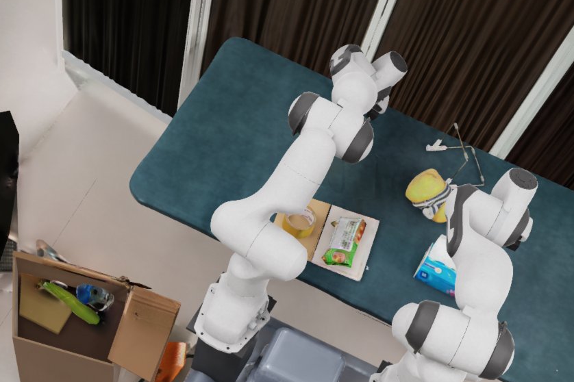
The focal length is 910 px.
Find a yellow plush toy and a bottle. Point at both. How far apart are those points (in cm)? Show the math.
Yellow plush toy: pixel (429, 182), depth ≈ 266.5 cm
Bottle: pixel (92, 298), depth ≈ 286.0 cm
Difference in the image plane ≈ 108.4 cm
Depth difference = 286.0 − 266.5 = 19.5 cm
Straight-line distance = √(difference in the image plane² + depth difference²) = √(108.4² + 19.5²) = 110.1 cm
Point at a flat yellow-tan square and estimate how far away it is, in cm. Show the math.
Position in the image: (38, 296)
Edge pixels: (20, 291), (69, 316)
Size in the image = √((69 − 20)² + (316 − 291)²) = 55 px
Actual size ≈ 17.6 cm
Depth = focal length × actual size / size in the image = 910 × 17.6 / 55 = 291.2 cm
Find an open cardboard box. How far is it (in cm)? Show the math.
Position in the image: (139, 321)
Edge pixels: (12, 313), (162, 357)
Size in the image = √((162 − 12)² + (357 − 313)²) = 156 px
Actual size ≈ 50.0 cm
Depth = focal length × actual size / size in the image = 910 × 50.0 / 156 = 291.7 cm
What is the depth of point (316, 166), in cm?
209.8
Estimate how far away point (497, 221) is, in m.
2.03
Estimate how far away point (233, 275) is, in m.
2.28
